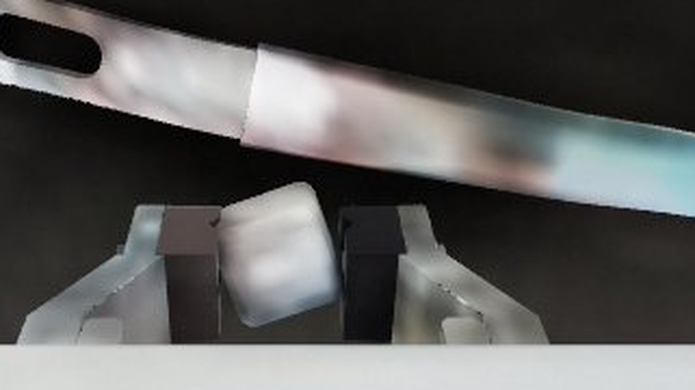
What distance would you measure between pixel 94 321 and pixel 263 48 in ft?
0.23

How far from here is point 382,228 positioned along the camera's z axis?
146 millimetres

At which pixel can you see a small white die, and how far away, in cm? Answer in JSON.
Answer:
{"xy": [282, 237], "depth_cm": 14.2}

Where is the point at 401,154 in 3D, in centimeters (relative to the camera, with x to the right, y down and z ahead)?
(1.1, -0.8, 17.7)

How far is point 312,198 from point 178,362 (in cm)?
5.1

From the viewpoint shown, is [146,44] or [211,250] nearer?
[211,250]

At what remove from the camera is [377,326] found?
147 mm

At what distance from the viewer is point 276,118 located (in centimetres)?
17.5

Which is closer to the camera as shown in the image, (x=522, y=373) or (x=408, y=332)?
(x=522, y=373)

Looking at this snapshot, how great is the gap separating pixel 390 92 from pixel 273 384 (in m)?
0.09

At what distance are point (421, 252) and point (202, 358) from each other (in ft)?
0.15

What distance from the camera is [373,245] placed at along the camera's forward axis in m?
0.14

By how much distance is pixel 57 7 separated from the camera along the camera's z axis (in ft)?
0.56

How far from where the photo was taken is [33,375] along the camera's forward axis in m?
0.10

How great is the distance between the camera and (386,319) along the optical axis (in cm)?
14.7

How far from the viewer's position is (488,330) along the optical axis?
4.83 inches

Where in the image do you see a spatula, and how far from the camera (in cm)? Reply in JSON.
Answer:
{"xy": [486, 154], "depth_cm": 17.8}

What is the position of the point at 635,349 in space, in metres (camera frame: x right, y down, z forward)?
(0.035, 0.019, 0.110)

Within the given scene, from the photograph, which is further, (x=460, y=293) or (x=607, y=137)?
(x=607, y=137)
